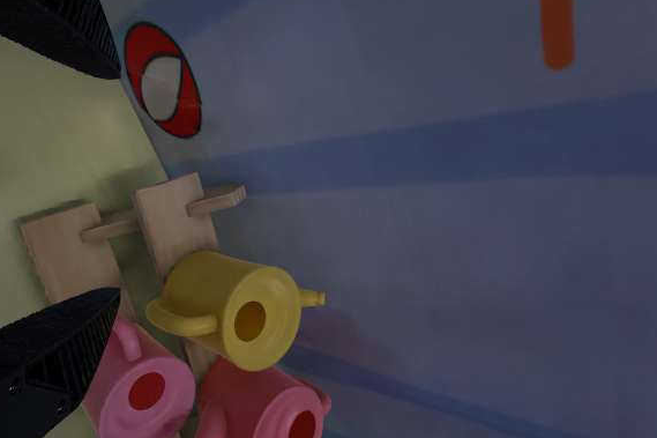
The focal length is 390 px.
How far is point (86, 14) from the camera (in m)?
0.136
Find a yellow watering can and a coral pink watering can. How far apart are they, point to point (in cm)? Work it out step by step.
Yellow watering can: at (225, 304), depth ≈ 34.0 cm
Coral pink watering can: at (293, 411), depth ≈ 39.1 cm
Difference in the image plane ≈ 13.8 cm
Depth difference = 39.1 - 34.0 = 5.1 cm
Total distance = sqrt(difference in the image plane^2 + depth difference^2) = sqrt(13.8^2 + 5.1^2) = 14.7 cm
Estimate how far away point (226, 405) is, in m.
0.403
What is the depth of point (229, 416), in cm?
39.3
